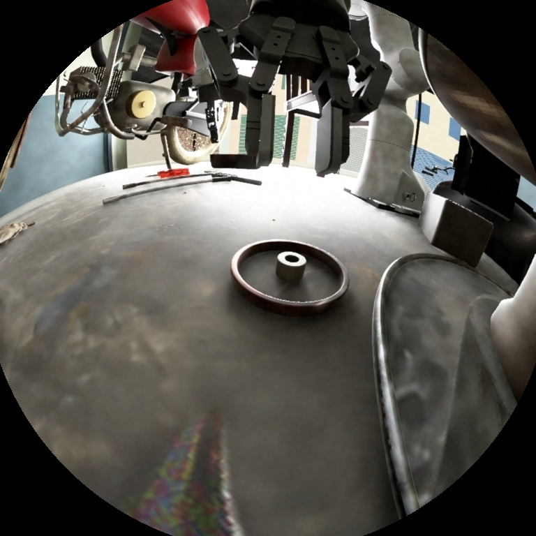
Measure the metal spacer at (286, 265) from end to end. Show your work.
True span ≈ 1.6 cm
Endpoints: (276, 264), (304, 269)
Apparent span = sqrt((304 - 276)^2 + (269 - 264)^2) = 28 px
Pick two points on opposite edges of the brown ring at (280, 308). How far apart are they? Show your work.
True span ≈ 6.4 cm
Endpoints: (230, 268), (348, 288)
Apparent span = sqrt((348 - 230)^2 + (288 - 268)^2) = 120 px
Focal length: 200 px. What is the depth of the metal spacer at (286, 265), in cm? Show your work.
Depth = focal length * true span / apparent span = 200 * 1.6 / 28 = 11.4 cm
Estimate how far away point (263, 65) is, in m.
0.064
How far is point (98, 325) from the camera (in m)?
0.066
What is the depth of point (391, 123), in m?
0.274
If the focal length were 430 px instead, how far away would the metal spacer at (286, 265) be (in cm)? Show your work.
Depth = focal length * true span / apparent span = 430 * 1.6 / 28 = 24.6 cm
